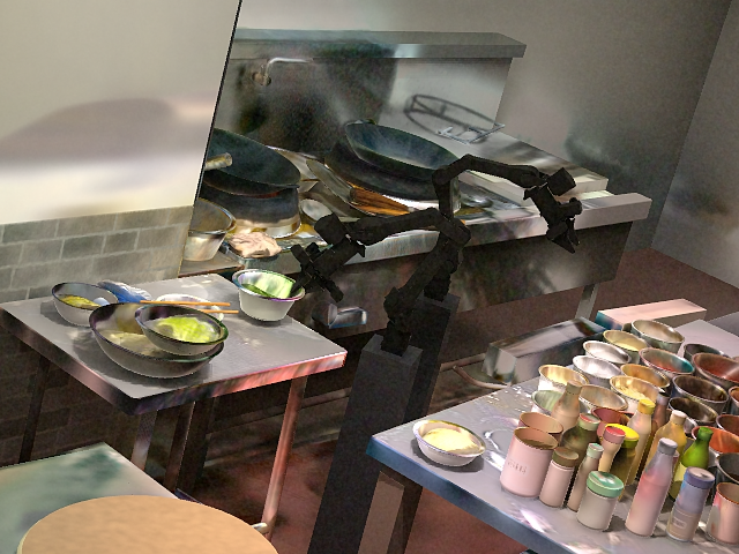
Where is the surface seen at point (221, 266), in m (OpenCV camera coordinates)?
(-0.421, -0.031, 4.506)

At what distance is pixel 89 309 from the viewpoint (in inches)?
148.38

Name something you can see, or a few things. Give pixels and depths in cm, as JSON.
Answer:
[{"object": "steel bowl", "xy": [275, 308], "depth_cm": 407.1}, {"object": "large bowl", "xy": [121, 321], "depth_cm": 379.7}]

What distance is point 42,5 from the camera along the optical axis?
3.563 meters

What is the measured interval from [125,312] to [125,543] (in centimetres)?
107.6

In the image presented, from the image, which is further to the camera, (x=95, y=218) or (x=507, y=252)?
(x=507, y=252)

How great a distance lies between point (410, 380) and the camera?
4301 mm

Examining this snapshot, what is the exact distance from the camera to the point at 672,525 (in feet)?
11.744

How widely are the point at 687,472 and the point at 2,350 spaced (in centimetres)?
167.3

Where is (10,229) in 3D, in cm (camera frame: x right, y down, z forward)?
(-85.0, -11.4, 376.5)

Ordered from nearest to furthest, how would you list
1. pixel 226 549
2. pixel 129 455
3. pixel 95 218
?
pixel 226 549, pixel 95 218, pixel 129 455

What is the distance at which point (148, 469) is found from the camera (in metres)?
4.940

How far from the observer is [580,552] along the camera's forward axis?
3.417 m

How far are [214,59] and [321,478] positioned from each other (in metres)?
1.668

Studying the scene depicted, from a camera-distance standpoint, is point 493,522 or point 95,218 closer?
point 493,522

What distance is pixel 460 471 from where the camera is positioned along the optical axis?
3641 millimetres

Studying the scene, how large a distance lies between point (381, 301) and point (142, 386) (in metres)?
1.762

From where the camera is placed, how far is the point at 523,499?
3589mm
